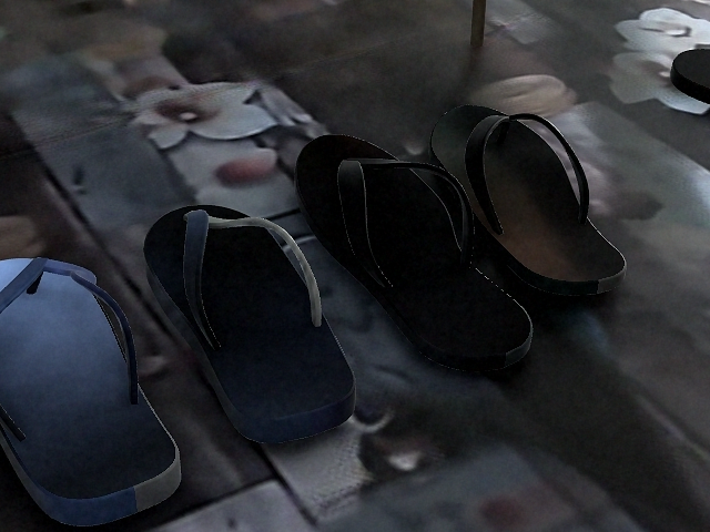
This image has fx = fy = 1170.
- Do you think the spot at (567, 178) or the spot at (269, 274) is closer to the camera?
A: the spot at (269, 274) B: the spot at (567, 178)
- A: the spot at (269, 274)
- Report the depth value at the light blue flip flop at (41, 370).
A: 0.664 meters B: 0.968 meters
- A: 0.664 meters
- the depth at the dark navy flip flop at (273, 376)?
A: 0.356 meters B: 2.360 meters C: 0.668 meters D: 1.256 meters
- C: 0.668 meters
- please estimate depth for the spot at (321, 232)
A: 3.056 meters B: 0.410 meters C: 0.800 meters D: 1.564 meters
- C: 0.800 meters
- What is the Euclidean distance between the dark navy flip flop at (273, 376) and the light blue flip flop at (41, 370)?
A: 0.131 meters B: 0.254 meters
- A: 0.131 meters
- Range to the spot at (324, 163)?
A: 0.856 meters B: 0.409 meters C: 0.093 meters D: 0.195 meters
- A: 0.856 meters
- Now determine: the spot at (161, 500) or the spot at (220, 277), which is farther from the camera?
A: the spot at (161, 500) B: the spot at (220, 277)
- B: the spot at (220, 277)
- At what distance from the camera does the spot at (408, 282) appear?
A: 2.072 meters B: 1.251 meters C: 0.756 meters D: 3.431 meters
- C: 0.756 meters
